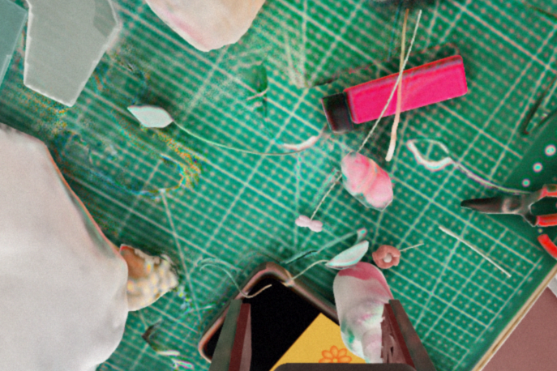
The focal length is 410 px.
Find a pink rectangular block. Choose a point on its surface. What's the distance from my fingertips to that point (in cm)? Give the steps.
Where the fingertips would meet: at (315, 328), depth ≈ 14.6 cm
Pink rectangular block: at (452, 82), depth ≈ 22.8 cm
Forward = object depth − fingertip depth = 22.8 − 14.6 = 8.2 cm
Right of the fingertips ≈ 8.1 cm
Down from the fingertips ≈ -10.1 cm
Straight-line distance = √(forward² + right² + down²) = √(8.2² + 8.1² + (-10.1)²) = 15.3 cm
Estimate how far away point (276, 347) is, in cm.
25.5
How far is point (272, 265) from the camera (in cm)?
25.1
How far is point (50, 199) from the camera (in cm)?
22.9
